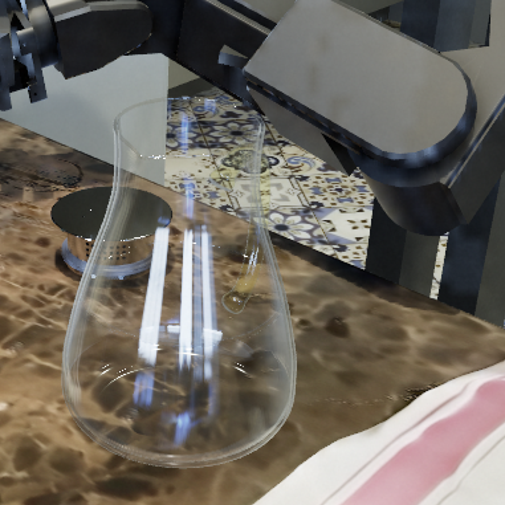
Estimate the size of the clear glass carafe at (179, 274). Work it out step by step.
Physical size ≈ 21.0 cm
Edges: (179, 97), (179, 467)
Apparent size = 467 - 97 = 370 px
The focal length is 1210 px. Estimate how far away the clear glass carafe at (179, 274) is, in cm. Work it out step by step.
Distance = focal length * physical size / apparent size = 1210 * 21.0 / 370 = 68.7 cm
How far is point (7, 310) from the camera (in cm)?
85.7
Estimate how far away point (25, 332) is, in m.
0.83
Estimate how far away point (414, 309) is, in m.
0.85
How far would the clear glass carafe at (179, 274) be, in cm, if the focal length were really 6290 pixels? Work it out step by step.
Distance = focal length * physical size / apparent size = 6290 * 21.0 / 370 = 357.0 cm
